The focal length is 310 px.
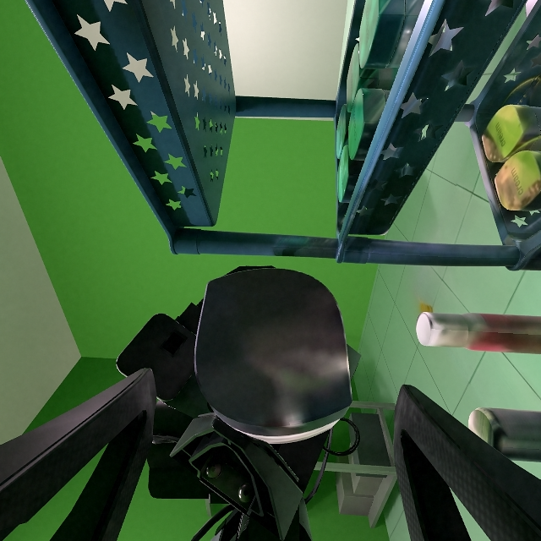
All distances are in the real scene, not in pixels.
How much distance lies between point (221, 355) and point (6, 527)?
5.7cm

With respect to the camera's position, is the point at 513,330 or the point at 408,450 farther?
the point at 513,330

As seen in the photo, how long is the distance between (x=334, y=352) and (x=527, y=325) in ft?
0.740

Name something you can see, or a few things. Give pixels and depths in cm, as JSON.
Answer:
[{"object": "blue plastic rack", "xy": [88, 66], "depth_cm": 14.4}, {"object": "slim cosmetic bottle", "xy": [514, 338], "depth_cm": 23.4}]

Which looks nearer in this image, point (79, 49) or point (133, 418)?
point (133, 418)

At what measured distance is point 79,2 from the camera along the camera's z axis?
12.2 cm

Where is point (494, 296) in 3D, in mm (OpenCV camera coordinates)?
(819, 94, 1133)

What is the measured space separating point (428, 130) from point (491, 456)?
0.605 ft

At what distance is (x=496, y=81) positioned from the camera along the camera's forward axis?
0.299 meters

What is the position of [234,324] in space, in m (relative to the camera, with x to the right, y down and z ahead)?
(-0.012, 0.018, 0.103)

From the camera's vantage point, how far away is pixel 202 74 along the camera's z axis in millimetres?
208

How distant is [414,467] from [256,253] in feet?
0.663

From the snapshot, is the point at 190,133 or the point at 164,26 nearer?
the point at 164,26

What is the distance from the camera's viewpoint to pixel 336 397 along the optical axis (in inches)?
3.46

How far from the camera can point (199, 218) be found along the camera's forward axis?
0.253m

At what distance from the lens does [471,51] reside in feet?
0.416

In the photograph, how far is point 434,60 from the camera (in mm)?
131

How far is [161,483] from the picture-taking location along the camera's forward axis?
241 mm
